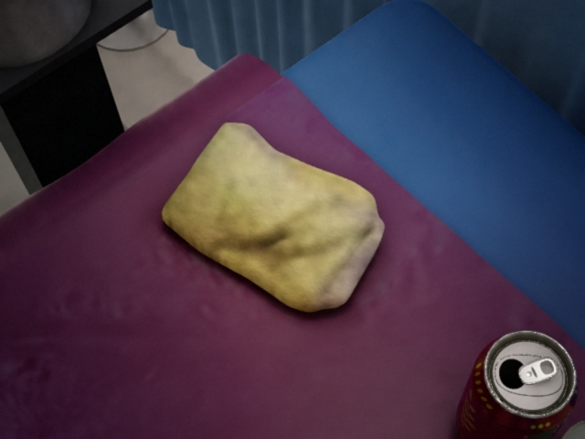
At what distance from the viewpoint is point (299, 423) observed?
2.311 ft

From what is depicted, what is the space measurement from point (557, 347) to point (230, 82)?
380 mm

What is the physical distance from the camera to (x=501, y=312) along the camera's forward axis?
2.425 ft

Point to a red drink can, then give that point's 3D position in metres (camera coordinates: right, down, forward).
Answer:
(530,367), at (0.145, 0.090, 0.602)

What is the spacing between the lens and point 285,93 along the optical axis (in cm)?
83.8

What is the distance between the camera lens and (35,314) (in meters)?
0.75

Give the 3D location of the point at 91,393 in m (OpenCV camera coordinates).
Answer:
(-0.146, 0.127, 0.720)

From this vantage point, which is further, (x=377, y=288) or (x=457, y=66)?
(x=457, y=66)

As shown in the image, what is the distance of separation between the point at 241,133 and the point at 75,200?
14.6cm

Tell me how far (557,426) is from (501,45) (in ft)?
1.36

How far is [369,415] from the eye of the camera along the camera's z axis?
2.315 feet

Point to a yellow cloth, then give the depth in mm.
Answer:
(281, 209), 742 mm

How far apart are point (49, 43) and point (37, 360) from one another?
283 millimetres

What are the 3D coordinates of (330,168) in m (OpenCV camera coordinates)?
(0.031, -0.041, 0.802)

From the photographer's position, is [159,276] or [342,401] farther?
[159,276]

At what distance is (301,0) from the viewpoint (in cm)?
120.6

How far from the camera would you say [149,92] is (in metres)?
1.75

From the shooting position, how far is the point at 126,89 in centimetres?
175.9

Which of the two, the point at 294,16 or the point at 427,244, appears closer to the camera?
the point at 427,244
